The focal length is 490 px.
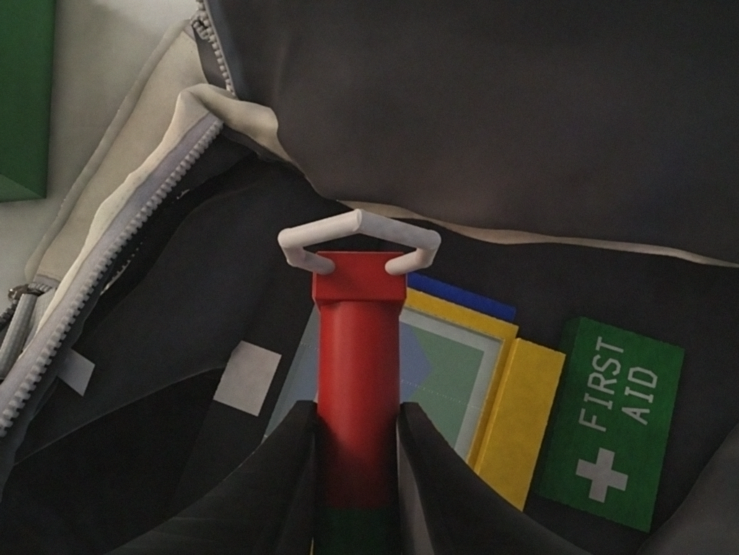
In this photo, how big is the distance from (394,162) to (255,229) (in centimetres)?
8.0

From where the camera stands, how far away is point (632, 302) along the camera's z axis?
298 mm

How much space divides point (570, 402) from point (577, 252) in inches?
3.75

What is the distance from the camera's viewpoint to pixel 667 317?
0.971 ft

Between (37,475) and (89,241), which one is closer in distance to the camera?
(89,241)

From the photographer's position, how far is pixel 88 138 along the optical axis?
12.95 inches

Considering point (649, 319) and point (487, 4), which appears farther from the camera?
point (649, 319)

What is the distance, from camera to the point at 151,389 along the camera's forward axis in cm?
21.5

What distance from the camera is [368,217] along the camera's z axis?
8.6 cm

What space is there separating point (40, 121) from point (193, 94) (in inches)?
6.47

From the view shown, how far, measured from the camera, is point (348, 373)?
0.11 meters

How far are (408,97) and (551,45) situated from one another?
5.2 centimetres

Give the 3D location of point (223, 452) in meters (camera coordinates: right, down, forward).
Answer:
(-0.067, 0.080, 0.226)

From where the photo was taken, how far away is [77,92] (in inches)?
13.23

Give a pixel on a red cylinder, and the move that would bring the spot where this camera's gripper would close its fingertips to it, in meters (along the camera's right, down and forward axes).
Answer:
(342,518), offset (-0.003, 0.010, -0.020)

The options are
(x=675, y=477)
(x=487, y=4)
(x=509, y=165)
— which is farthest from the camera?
(x=675, y=477)

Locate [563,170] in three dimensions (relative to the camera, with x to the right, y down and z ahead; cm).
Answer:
(7.2, -4.0, 18.2)

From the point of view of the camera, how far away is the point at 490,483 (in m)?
0.22
